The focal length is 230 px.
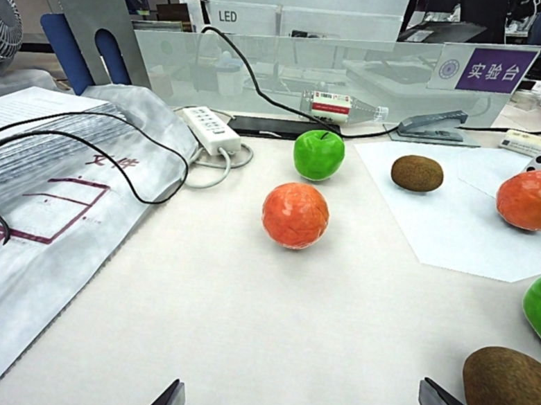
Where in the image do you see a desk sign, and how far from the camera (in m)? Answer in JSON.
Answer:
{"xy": [513, 62], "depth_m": 0.452}

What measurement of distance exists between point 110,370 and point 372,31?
2.508ft

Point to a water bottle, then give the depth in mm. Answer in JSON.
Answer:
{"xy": [340, 109], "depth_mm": 501}

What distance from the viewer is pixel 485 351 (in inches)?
6.48

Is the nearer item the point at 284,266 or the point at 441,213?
the point at 284,266

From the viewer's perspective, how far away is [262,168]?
0.403 meters

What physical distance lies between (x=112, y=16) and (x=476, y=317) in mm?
750

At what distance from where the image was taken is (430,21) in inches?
20.88

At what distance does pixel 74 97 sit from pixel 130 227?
305mm

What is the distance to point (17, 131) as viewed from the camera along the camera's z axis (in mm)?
315

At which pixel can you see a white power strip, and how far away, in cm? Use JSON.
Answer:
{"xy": [216, 133], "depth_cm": 40.1}

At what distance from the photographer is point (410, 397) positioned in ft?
0.574

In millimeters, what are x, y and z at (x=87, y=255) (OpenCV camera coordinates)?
(-198, 56, 251)

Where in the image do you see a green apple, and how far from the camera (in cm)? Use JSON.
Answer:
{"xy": [315, 163], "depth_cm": 33.2}

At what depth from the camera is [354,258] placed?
0.266 metres

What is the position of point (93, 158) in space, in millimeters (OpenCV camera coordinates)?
(-263, -68, 343)

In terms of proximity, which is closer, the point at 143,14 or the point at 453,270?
the point at 453,270

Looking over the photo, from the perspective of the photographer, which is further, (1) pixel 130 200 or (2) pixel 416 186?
(2) pixel 416 186

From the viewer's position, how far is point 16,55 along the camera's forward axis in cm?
108.7

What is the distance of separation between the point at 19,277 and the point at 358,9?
0.781 meters

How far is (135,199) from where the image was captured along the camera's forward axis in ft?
1.001
